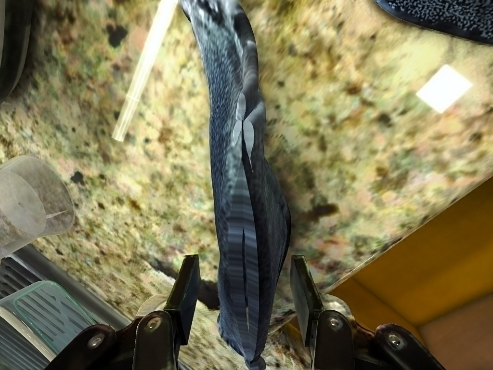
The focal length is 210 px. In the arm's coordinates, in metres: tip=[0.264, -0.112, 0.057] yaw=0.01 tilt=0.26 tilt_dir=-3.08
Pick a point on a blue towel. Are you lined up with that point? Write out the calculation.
Blue towel: at (216, 23)
Spot straight below the gripper: (248, 257)
Offset right in the picture ≈ -0.019 m
Offset up in the picture ≈ 0.128 m
Picture right, in the arm's axes = (cos(yaw), sin(yaw)) = (cos(0.01), sin(0.01)) = (1.000, 0.010)
Picture up, in the arm's axes = (-sin(yaw), cos(yaw)) = (-0.010, 1.000)
Move = offset right × picture right + offset up × picture up = -0.019 × (1.000, 0.010) + 0.128 × (-0.010, 1.000) = (-0.020, 0.128) m
New position = tip + move = (0.264, -0.112) + (-0.020, 0.128) = (0.244, 0.016) m
Length of the move = √((-0.020)² + 0.128²) = 0.130 m
Lined up (within 0.02 m)? 0.130 ≥ 0.02, so no
